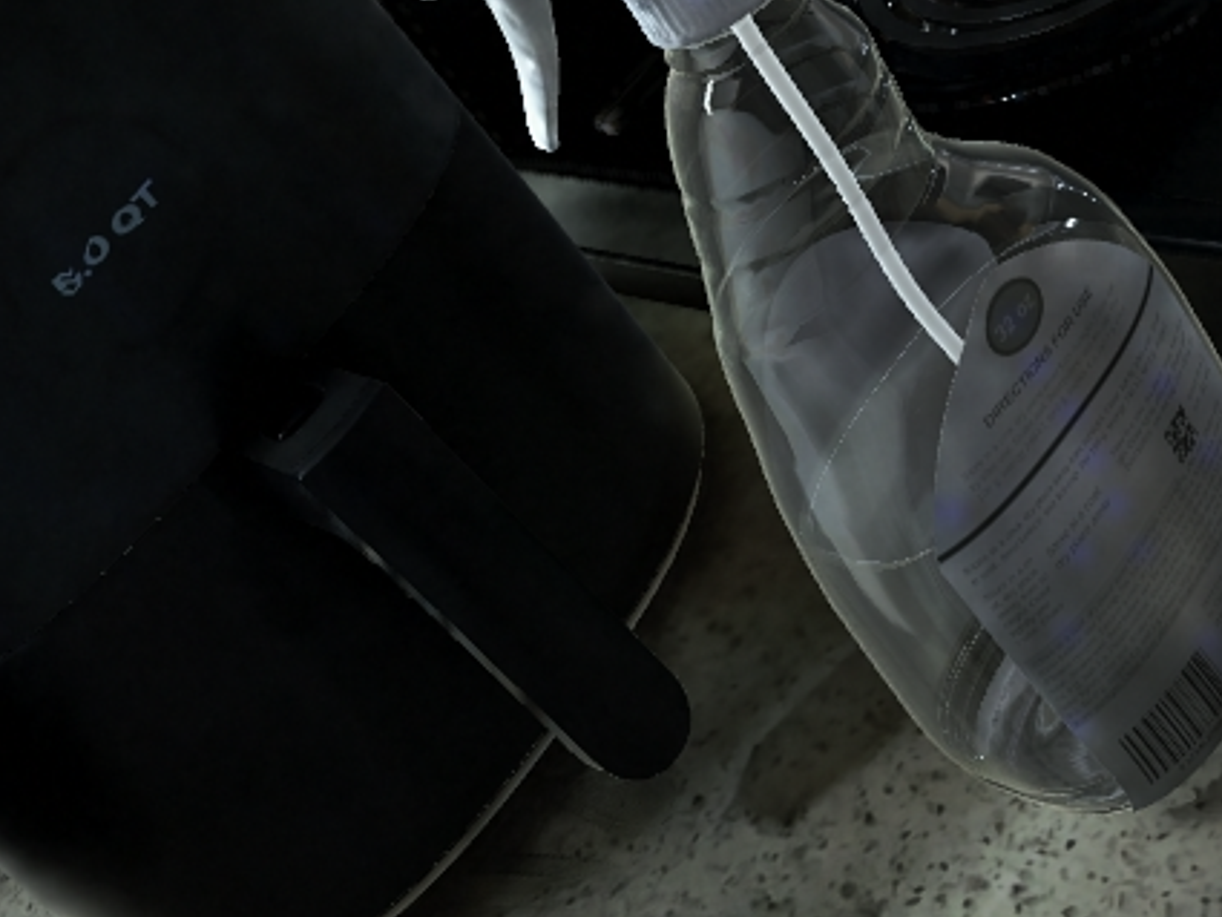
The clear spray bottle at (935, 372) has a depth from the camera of 16.4 inches.
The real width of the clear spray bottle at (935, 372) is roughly 4.2 inches.
